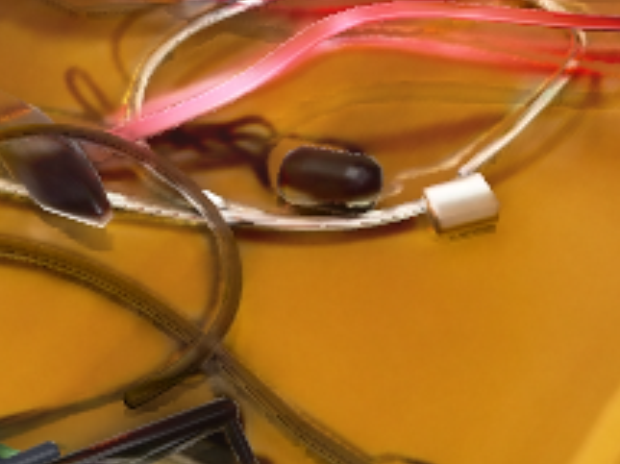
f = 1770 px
Q: What is the direct line distance between the spot at pixel <4, 125> and the spot at pixel <67, 257> (centimetres)? Tell me briefly.
A: 7.8 cm
Q: From the camera, how far is the spot at pixel <558, 90> (centimetres)? Answer in a sentence.
A: It's 63.4 cm away.
Q: What depth would a depth sensor at the camera report for the spot at pixel <168, 208> (centimetres)? Tell me briefly.
A: Depth: 57.6 cm.
Q: i need the depth for the spot at pixel <4, 125>
Report lengths in centimetres. Tell me briefly.
A: Around 61.0 cm.
